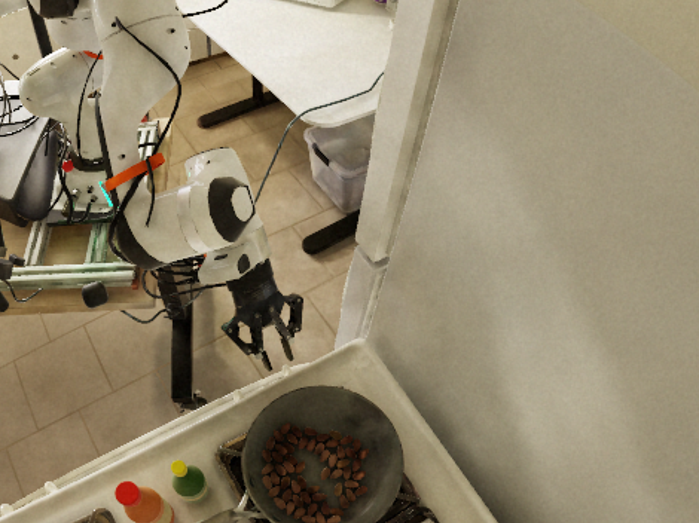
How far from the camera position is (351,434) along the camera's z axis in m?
0.69

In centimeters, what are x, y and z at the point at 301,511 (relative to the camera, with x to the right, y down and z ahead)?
(-5.8, 31.4, 60.9)

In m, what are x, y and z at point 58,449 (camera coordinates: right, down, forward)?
(-0.956, 0.610, 1.473)

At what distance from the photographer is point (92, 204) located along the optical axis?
1.10 m

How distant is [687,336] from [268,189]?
80.02 inches

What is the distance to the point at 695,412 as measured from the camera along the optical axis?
35.8 centimetres

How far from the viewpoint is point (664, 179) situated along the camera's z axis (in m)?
0.33

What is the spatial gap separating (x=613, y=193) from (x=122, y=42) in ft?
1.77

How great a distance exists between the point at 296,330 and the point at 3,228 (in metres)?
0.84

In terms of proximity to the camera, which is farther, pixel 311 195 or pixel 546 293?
pixel 311 195

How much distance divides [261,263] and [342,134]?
1442 mm

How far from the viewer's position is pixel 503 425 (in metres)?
0.62

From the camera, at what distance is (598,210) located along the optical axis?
39.0 centimetres

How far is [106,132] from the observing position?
24.09 inches

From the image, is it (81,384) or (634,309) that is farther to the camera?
(81,384)

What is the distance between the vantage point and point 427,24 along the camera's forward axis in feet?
1.52

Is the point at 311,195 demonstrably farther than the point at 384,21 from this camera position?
Yes
